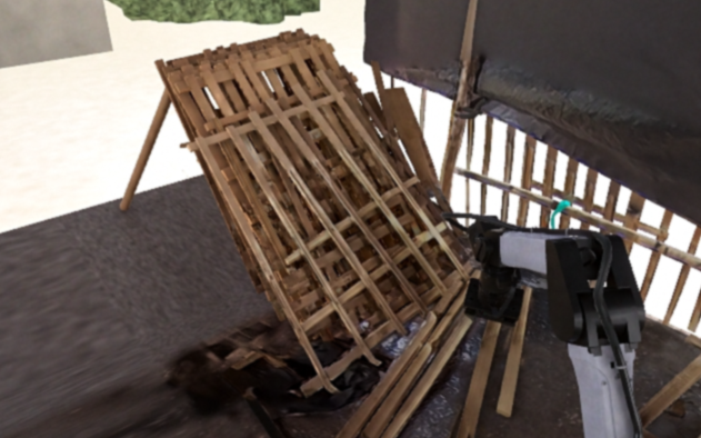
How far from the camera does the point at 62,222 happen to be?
1.526 meters

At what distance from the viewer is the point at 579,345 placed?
2.289ft

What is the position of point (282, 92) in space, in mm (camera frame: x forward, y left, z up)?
(1280, 151, 280)

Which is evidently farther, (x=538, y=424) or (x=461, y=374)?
(x=461, y=374)

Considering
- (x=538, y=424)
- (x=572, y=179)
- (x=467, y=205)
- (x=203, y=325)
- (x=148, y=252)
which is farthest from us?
(x=467, y=205)

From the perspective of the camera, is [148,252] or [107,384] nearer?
[107,384]

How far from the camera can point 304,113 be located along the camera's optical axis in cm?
130.7

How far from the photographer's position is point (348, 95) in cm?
135.3

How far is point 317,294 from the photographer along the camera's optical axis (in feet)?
3.645

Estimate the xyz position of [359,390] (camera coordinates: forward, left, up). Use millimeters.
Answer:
(1024, -16, -304)

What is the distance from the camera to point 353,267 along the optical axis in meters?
1.156

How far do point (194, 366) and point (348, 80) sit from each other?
732 millimetres

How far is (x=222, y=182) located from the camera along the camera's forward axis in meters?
1.065

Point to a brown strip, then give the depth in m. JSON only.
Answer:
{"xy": [352, 424], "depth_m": 0.957}

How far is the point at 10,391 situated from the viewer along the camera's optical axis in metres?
1.019

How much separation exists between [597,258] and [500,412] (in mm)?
376

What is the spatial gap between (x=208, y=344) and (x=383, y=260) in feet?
1.278

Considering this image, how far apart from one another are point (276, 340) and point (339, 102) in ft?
1.788
